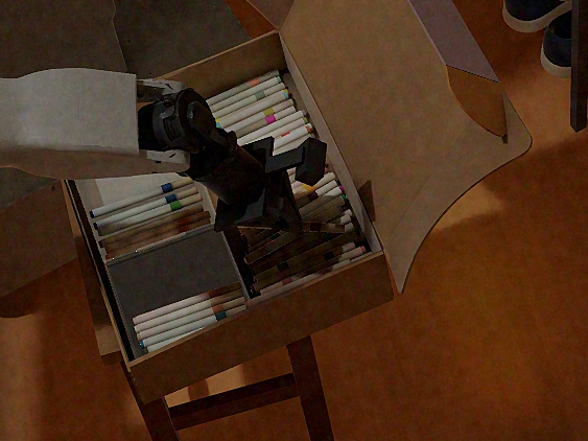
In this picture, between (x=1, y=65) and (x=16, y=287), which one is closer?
(x=1, y=65)

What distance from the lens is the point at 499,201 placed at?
2667 mm

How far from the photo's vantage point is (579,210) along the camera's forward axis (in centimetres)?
264.4

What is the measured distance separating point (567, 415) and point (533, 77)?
0.554m

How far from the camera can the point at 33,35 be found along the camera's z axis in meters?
2.397

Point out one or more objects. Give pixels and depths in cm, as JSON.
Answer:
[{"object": "marker", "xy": [142, 196], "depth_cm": 216.9}]

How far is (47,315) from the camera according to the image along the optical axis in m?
2.655

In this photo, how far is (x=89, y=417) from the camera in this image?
8.400 ft

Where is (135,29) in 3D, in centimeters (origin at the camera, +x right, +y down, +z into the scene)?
(-22.0, -26.4, 258.3)

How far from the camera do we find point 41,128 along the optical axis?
6.100 feet

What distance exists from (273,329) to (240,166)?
0.187 metres

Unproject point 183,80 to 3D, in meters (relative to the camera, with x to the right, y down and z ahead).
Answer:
(-0.130, -0.164, 2.199)

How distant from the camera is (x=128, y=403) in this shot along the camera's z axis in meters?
2.564

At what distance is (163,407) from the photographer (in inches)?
88.51

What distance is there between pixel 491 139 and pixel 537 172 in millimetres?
871

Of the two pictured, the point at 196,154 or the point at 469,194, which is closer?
the point at 196,154

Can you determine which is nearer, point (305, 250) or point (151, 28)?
point (305, 250)

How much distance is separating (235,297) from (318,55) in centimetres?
29.1
